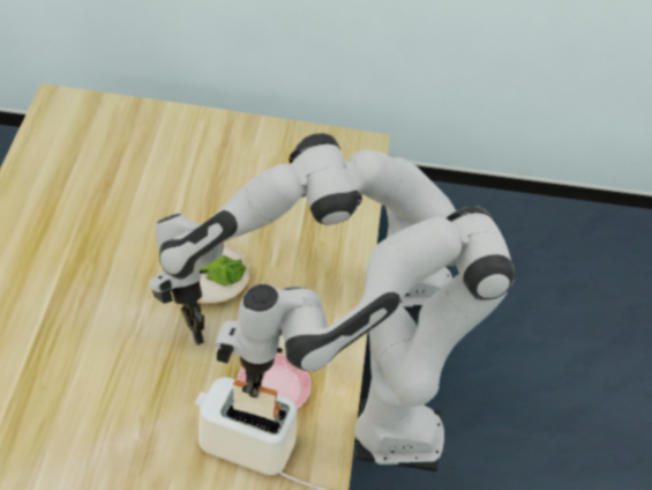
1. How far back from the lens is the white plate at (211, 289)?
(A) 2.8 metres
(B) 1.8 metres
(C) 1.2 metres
(A) 2.8 metres
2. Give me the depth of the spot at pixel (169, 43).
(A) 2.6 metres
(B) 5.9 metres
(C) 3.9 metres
(C) 3.9 metres
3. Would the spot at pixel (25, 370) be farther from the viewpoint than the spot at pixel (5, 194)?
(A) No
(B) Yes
(A) No
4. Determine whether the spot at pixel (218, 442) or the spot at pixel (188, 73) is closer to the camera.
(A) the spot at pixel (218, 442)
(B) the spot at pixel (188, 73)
(A) the spot at pixel (218, 442)
